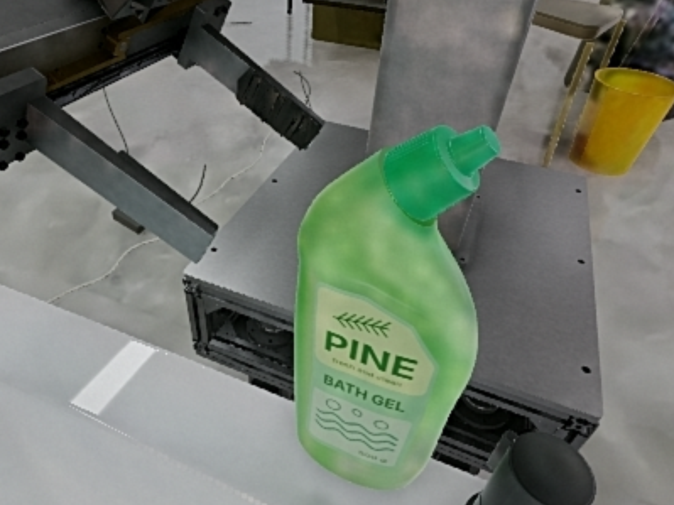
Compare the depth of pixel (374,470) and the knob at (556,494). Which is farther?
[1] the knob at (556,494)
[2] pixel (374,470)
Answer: 2
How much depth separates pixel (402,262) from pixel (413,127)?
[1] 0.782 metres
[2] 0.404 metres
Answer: 2
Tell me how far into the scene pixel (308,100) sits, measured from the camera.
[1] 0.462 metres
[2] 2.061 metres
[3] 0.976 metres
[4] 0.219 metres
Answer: 2
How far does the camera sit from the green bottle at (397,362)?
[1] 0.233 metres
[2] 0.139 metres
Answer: 1
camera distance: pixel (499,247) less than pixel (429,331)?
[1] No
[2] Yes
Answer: 1
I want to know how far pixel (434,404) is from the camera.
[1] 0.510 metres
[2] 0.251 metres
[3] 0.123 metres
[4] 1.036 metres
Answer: 2
